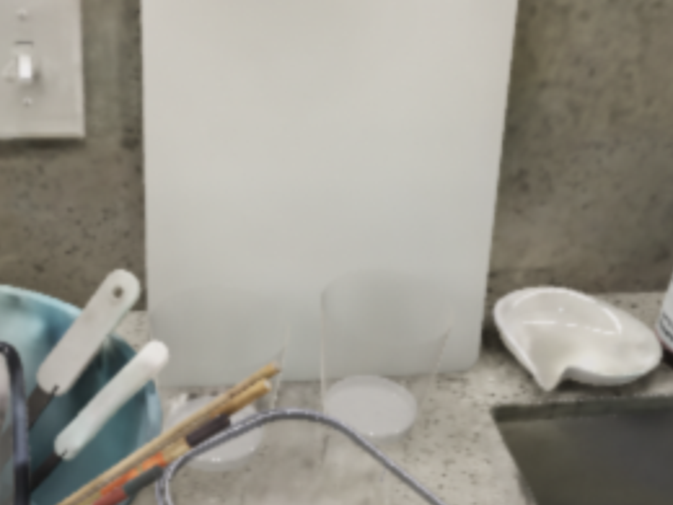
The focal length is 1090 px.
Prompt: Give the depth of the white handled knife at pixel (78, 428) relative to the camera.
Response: 0.610 metres

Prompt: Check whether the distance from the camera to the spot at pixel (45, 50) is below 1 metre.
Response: Yes

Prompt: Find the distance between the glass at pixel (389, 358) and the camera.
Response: 0.697 metres

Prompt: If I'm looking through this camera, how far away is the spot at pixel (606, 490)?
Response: 0.890 metres

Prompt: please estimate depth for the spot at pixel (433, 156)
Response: 0.771 metres

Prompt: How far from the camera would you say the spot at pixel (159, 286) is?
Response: 0.753 metres

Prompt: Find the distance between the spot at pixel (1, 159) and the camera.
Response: 0.766 metres

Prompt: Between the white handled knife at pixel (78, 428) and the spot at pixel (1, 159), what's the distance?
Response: 0.242 metres

